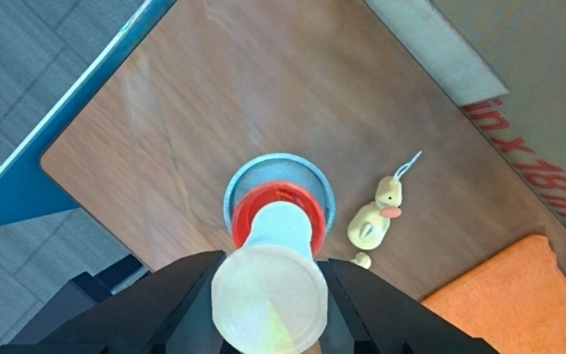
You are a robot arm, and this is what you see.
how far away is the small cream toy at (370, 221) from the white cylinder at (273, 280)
roughly 14.5 cm

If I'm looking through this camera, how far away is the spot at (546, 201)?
roughly 19.3 cm

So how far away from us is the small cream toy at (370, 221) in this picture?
roughly 16.8 cm

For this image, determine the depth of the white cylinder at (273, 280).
roughly 4.7 cm

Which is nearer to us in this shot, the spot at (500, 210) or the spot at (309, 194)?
the spot at (309, 194)

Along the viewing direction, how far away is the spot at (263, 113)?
roughly 18.6 cm

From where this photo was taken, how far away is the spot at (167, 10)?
roughly 17.8 cm

